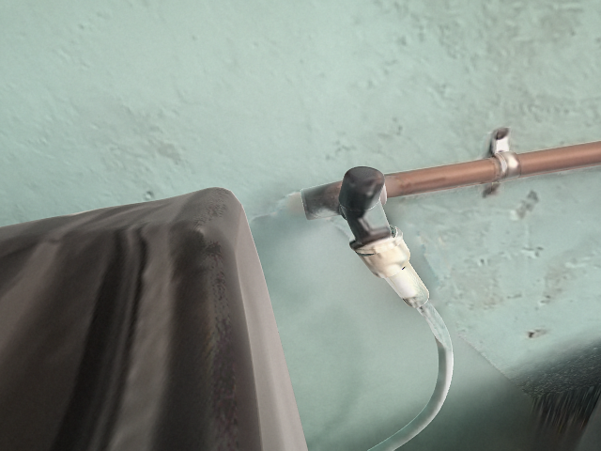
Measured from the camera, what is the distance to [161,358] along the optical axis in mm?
107

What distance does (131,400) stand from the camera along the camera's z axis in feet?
0.321

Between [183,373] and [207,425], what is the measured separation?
1.7 centimetres

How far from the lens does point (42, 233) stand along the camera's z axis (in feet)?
0.525

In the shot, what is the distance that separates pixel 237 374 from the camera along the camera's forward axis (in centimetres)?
10.7

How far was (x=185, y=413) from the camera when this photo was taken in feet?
0.301

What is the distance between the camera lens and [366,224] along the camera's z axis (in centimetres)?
25.7

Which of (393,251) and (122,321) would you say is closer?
(122,321)

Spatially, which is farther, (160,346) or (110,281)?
(110,281)

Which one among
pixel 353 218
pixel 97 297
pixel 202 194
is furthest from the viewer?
pixel 353 218

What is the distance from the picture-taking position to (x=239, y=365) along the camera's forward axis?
11.2 centimetres

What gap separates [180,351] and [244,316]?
3.2 centimetres

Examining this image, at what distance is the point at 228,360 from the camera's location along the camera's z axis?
0.109m

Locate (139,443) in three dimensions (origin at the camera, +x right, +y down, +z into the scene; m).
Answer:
(-0.039, 0.053, 0.087)

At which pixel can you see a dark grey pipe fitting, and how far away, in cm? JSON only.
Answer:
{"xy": [368, 230], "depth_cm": 26.0}

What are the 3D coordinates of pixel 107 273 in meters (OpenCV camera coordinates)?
(-0.076, 0.019, 0.141)

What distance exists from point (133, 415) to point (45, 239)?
101 millimetres

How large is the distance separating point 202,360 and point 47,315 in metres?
0.067
